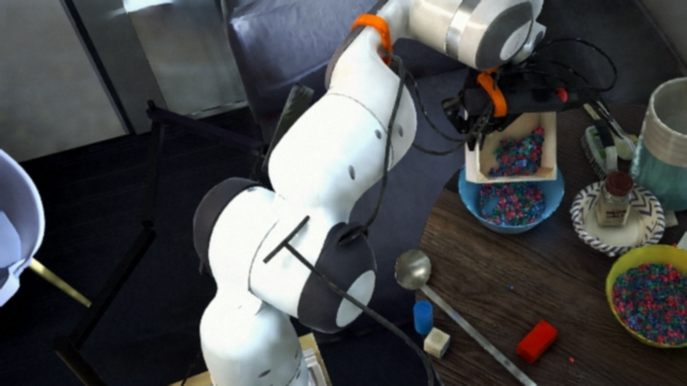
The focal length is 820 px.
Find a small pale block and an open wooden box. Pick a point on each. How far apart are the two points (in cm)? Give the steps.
Small pale block: pixel (441, 341), depth: about 126.1 cm
Open wooden box: pixel (527, 122), depth: about 134.5 cm
Offset in the image plane: about 37.8 cm
Depth offset = 134.5 - 126.1 = 8.4 cm
Straight-line distance = sqrt(offset in the image plane^2 + depth offset^2) = sqrt(37.8^2 + 8.4^2) = 38.7 cm
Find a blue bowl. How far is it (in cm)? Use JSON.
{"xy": [465, 187], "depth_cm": 141.0}
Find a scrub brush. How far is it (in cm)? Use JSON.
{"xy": [603, 136], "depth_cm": 141.6}
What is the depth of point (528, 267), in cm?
135.6
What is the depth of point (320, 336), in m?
2.381
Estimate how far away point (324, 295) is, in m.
0.818
